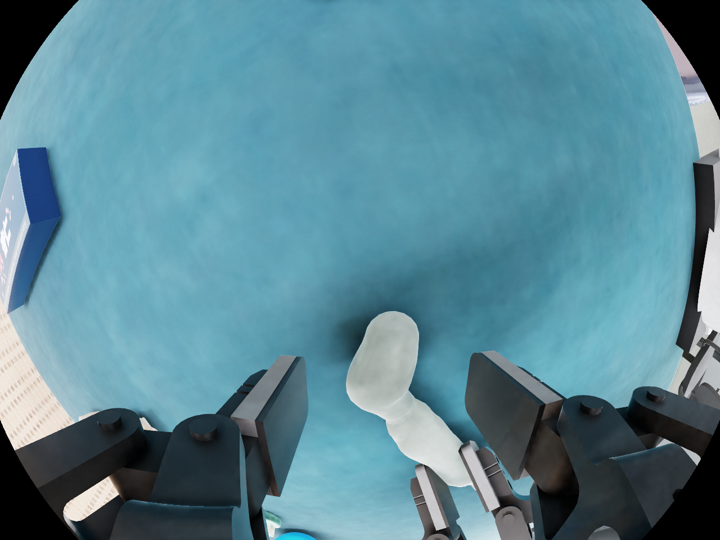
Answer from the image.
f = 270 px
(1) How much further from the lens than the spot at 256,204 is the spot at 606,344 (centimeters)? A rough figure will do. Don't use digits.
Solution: Two centimetres.
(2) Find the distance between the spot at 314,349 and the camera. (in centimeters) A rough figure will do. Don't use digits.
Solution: Eleven centimetres.
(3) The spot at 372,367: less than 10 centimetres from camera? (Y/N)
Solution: Y.
